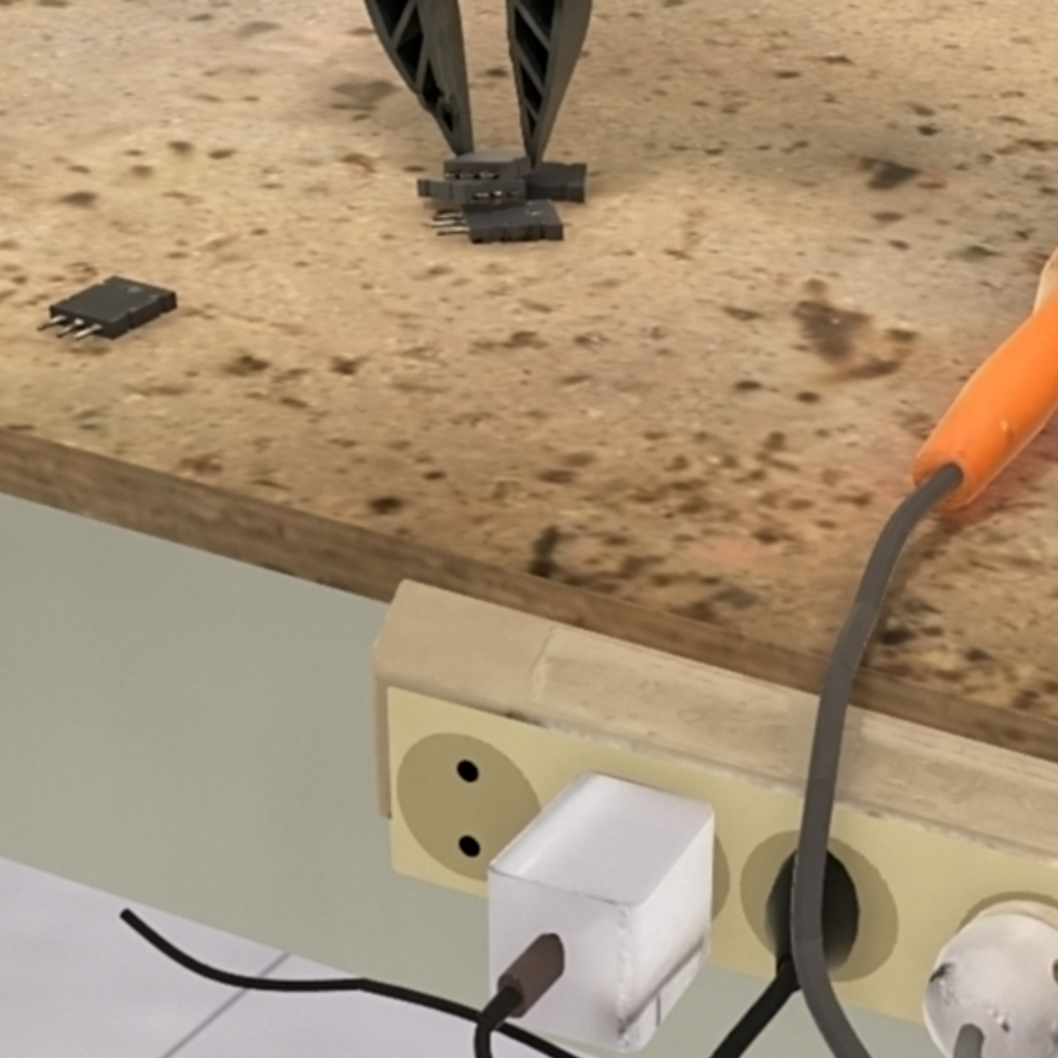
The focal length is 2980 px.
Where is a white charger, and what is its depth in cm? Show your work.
Location: (638, 872)
Opposite edges: (563, 1037), (634, 780)
Span in the image = √((634 - 563)² + (1037 - 780)²) = 267 px
Real span ≈ 5.6 cm
Distance = focal length · real span / span in the image = 2980 · 5.6 / 267 = 62.5 cm
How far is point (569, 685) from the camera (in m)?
0.63
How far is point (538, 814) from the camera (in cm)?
63.6
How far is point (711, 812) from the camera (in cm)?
61.2
